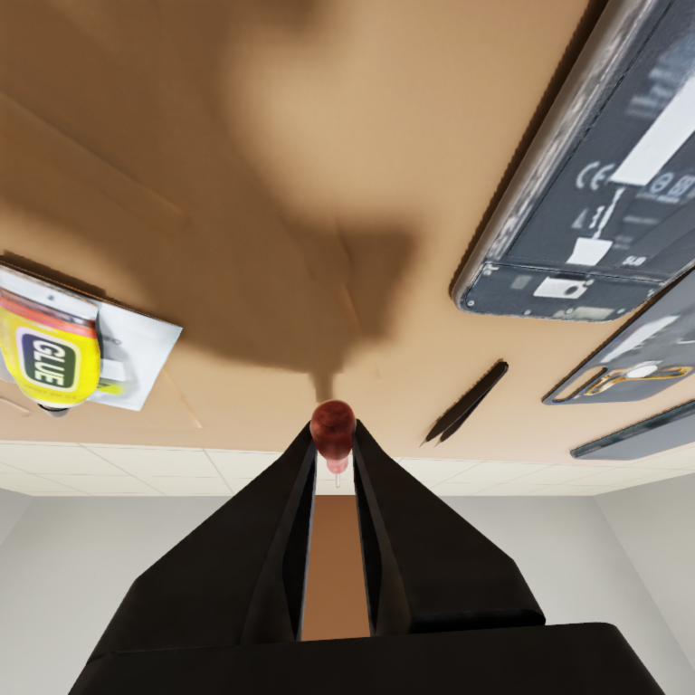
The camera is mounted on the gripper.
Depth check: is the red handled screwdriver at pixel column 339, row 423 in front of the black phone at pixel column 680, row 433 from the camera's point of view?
Yes

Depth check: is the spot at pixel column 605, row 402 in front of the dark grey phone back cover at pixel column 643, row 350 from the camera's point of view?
No

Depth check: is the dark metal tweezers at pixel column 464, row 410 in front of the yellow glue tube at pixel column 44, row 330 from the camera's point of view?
No

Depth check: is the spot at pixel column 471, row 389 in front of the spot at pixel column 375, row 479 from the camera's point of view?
No

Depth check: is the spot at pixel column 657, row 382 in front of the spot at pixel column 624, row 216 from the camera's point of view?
No

